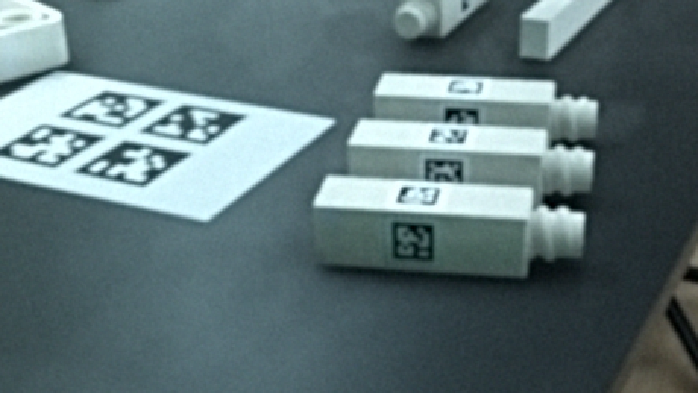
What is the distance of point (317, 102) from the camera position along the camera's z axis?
2.471ft

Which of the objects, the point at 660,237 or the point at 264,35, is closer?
the point at 660,237

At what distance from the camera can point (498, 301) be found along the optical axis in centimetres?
53.4

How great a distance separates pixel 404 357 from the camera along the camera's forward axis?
0.497 meters

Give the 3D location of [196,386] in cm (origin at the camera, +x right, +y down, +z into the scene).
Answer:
(-6.2, 7.7, 48.5)

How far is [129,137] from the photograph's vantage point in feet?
2.337

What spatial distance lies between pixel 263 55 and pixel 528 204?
33.3cm

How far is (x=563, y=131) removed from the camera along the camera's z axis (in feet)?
2.196

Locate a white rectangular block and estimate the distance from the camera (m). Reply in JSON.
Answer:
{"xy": [366, 231], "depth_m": 0.556}

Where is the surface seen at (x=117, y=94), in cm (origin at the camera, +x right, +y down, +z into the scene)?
(-14.7, -6.4, 77.4)

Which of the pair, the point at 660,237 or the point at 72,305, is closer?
the point at 72,305

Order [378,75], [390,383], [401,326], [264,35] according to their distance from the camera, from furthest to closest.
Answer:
[264,35] → [378,75] → [401,326] → [390,383]

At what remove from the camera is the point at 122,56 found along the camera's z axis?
838mm

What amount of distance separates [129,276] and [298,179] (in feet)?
0.410

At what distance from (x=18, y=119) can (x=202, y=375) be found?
1.023 ft

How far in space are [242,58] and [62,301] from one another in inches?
12.56

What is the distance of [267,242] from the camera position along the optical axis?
59.2 cm

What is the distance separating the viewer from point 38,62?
81.2 centimetres
